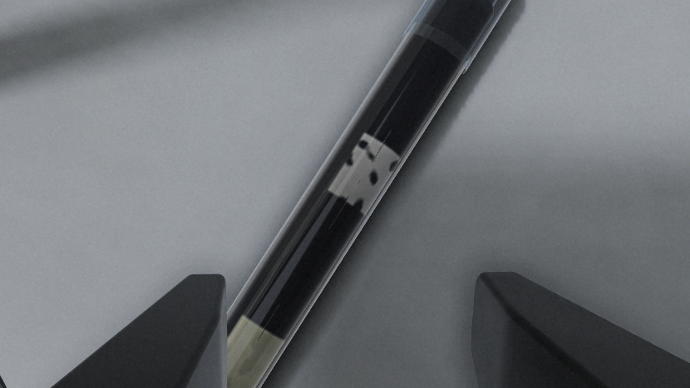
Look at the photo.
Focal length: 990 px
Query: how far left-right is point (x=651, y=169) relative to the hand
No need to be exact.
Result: 5 centimetres right.
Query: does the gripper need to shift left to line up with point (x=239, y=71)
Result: Yes.
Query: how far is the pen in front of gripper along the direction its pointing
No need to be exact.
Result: 2 centimetres.
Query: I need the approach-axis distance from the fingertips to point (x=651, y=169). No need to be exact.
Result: 3 centimetres.
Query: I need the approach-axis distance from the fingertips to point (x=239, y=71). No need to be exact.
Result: 4 centimetres.
